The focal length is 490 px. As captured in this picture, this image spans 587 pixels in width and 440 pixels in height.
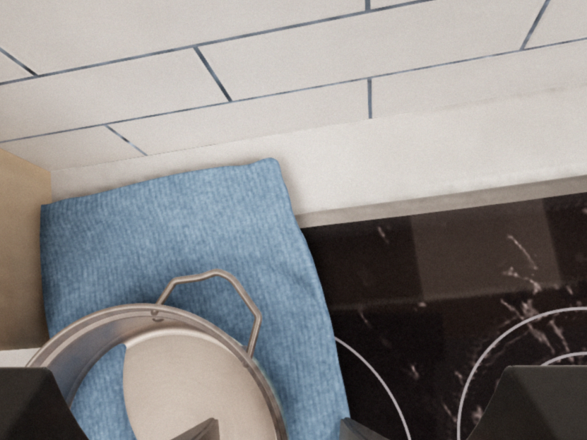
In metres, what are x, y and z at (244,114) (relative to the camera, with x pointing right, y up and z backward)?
(-0.019, 0.040, -0.187)

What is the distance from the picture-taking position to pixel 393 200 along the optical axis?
0.643 ft

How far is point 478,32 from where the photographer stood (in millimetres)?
150

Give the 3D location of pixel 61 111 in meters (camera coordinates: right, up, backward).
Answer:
(-0.081, 0.038, -0.169)

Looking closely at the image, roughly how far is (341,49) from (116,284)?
125mm

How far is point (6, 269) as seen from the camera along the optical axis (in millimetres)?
185

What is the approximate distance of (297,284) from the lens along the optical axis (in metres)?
0.187

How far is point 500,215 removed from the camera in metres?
0.184

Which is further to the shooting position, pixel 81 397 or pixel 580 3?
pixel 81 397

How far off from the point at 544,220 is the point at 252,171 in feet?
0.362

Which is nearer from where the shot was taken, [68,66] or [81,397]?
[68,66]

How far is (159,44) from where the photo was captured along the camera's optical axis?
137mm

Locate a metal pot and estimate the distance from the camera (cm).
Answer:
(157, 378), 18.8 cm

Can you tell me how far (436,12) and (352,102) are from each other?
55mm

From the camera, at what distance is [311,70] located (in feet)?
0.529

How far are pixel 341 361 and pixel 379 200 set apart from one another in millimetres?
64

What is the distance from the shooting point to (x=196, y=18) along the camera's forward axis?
0.420 ft

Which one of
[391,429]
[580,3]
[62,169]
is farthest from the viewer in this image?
[62,169]
